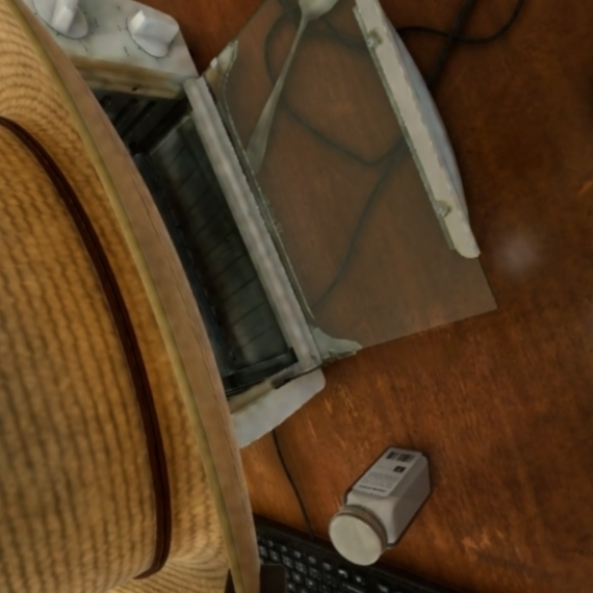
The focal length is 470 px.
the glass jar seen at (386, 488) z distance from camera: 36 cm
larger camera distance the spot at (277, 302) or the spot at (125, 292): the spot at (277, 302)
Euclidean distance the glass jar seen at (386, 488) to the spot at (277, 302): 18 cm
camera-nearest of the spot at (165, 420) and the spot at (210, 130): the spot at (165, 420)
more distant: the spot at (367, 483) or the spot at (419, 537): the spot at (419, 537)
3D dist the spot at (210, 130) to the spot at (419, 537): 42 cm
